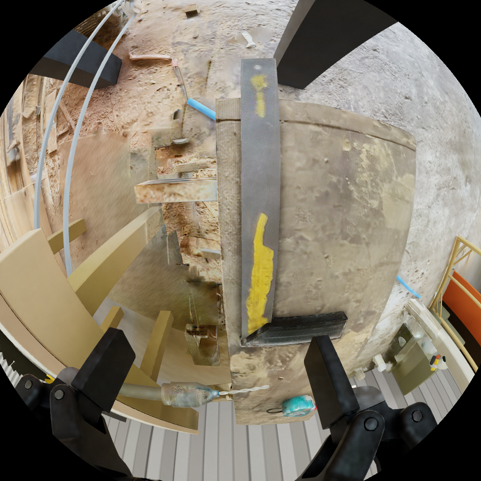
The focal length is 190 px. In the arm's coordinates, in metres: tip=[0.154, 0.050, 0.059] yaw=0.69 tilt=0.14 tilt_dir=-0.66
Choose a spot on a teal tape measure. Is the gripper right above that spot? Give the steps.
Teal tape measure: at (294, 403)
Where the gripper would land: (224, 237)
Offset right in the image: about 0.130 m
Offset up in the image: about -0.365 m
Image right, in the arm's axes = (cos(yaw), sin(yaw)) = (cos(0.69), sin(0.69)) = (0.771, 0.637)
Image up, in the arm's axes = (-sin(yaw), cos(yaw)) = (-0.637, 0.771)
Move = offset right * image right + offset up * image up = 0.130 * (0.771, 0.637) + (-0.365) * (-0.637, 0.771) = (0.333, -0.199) m
Target = tip + move = (0.154, 0.050) + (0.333, -0.199) = (0.487, -0.149) m
Length of the move = sqrt(0.333^2 + (-0.199)^2) = 0.388 m
Lined up (within 0.02 m)? 0.388 >= 0.02, so no
